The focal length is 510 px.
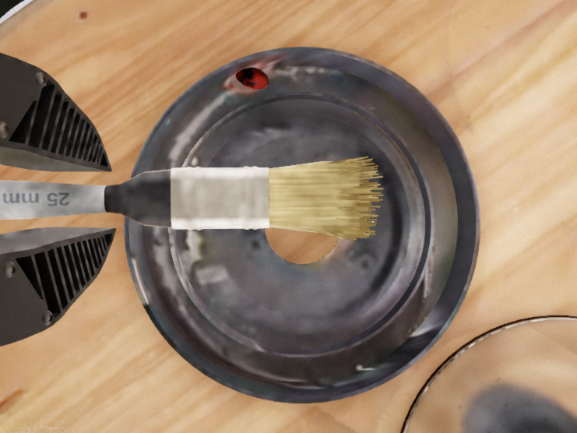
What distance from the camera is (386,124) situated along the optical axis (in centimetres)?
23.2

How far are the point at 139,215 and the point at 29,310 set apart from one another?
5.3cm

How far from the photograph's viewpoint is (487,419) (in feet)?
0.652

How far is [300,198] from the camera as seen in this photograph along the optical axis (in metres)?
0.176

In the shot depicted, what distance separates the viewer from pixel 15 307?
0.414ft

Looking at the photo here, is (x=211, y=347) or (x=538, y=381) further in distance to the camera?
(x=211, y=347)

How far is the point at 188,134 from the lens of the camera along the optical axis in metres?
0.236

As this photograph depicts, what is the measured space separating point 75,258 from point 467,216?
0.165 metres

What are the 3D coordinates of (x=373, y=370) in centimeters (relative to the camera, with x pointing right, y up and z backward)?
(3.9, -7.1, -23.4)

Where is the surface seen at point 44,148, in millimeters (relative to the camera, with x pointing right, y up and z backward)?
(-68, 19, -141)

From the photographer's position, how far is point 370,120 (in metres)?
0.238

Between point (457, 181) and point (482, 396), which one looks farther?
point (457, 181)

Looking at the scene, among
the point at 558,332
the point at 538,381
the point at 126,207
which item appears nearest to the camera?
the point at 126,207

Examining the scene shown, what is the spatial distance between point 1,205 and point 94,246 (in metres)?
0.039

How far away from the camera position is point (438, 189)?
240mm

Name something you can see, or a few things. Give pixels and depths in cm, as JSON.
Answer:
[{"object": "paintbrush", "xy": [231, 202], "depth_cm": 17.6}]

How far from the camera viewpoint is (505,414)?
19.3 cm

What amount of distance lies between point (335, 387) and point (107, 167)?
13.7 centimetres
